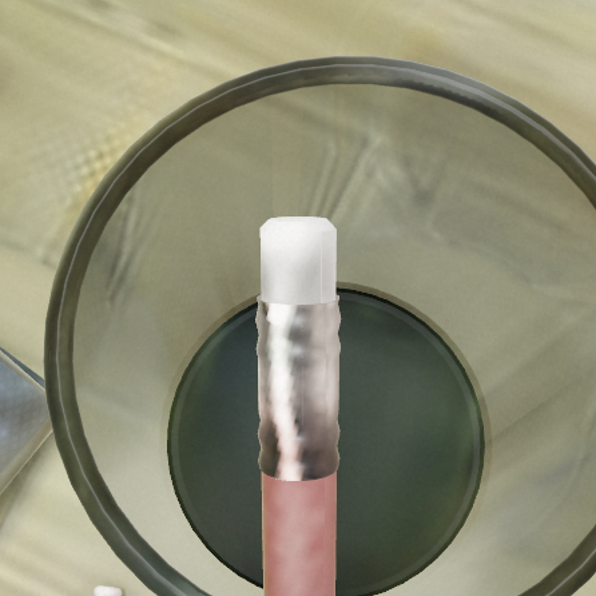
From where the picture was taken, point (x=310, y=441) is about 7.5 cm away.
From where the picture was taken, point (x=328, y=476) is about 7.7 cm away.
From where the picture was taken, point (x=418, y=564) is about 20.6 cm away.
